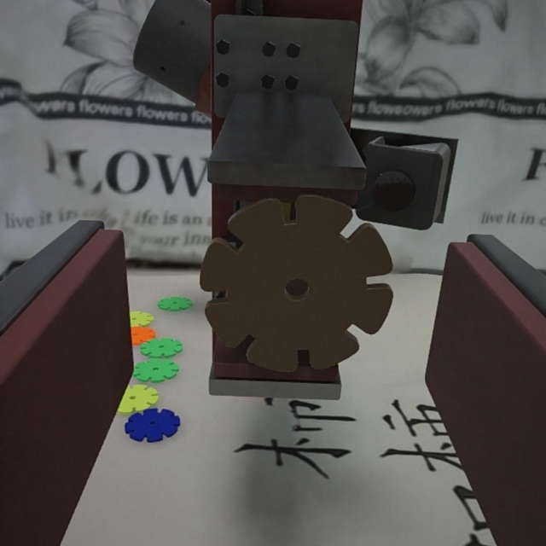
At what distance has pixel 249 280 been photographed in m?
0.091

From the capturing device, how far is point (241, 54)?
0.143 meters

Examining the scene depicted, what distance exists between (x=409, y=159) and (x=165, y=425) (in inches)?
9.25

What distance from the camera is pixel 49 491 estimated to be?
51 mm

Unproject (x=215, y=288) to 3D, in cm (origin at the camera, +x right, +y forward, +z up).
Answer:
(-1.0, 9.1, -0.3)

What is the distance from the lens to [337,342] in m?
0.096

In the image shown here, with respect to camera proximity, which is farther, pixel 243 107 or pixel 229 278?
pixel 243 107

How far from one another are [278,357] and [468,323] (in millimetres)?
40

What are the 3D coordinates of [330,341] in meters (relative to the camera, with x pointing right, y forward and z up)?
(0.010, 0.096, -0.012)

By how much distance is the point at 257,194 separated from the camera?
86mm

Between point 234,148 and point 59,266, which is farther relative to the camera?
point 234,148

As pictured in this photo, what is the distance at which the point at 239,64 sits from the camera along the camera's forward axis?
0.471ft

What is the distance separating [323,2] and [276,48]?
2.2 centimetres

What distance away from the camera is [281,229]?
8.7 cm

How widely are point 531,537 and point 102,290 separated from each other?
2.05 inches

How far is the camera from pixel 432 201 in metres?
0.157

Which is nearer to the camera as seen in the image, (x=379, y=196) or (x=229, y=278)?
(x=229, y=278)
